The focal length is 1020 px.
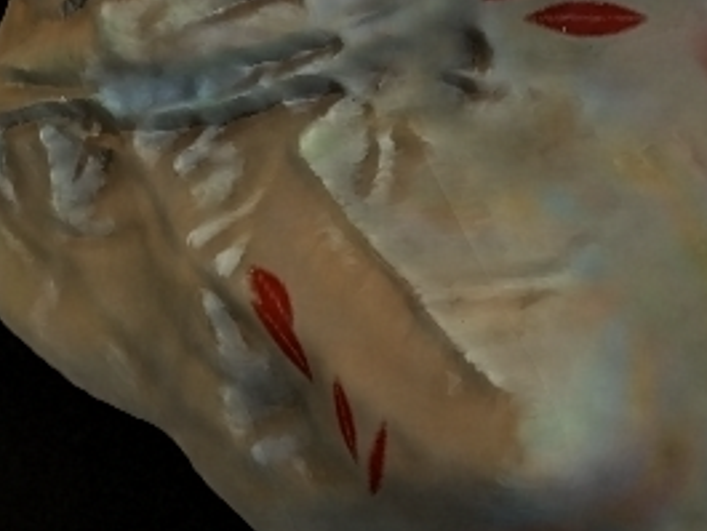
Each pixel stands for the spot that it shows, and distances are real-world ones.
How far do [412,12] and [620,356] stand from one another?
3.86 inches

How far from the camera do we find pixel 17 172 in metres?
0.280

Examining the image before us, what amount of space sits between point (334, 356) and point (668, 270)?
86mm

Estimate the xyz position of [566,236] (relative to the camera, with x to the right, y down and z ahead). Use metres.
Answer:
(0.048, -0.007, 0.239)

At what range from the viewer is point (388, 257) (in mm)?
220

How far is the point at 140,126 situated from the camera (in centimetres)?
26.1

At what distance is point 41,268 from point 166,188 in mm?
56

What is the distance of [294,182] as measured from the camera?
0.247m

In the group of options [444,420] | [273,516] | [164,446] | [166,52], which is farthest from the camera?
[164,446]

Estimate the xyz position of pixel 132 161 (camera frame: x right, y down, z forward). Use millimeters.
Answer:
(-58, -27, 262)

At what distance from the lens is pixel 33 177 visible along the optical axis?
0.905ft

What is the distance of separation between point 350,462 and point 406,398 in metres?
0.032

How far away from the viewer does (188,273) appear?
244mm

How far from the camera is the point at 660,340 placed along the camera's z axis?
235 millimetres

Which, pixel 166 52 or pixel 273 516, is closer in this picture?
pixel 166 52

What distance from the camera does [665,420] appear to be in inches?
8.99

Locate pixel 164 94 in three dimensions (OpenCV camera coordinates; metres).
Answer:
(-0.048, -0.044, 0.257)

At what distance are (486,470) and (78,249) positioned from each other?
135mm

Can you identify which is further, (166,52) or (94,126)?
(94,126)

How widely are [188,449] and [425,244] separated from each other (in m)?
0.099

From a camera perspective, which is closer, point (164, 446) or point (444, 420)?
point (444, 420)

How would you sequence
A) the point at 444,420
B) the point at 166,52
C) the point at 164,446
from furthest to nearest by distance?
the point at 164,446, the point at 166,52, the point at 444,420

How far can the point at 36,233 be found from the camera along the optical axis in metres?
0.284
